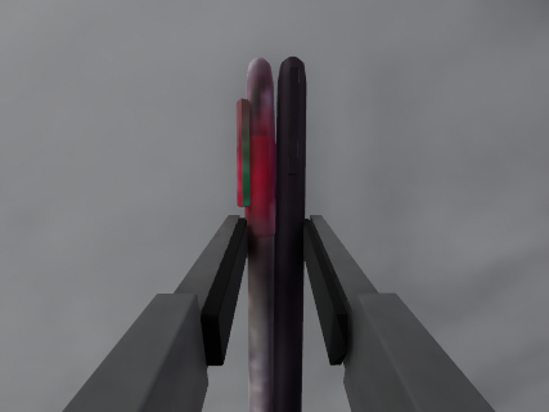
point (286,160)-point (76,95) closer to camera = point (286,160)
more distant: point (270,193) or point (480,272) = point (480,272)
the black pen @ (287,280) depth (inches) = 3.0
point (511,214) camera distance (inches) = 5.3
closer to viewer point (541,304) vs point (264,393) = point (264,393)
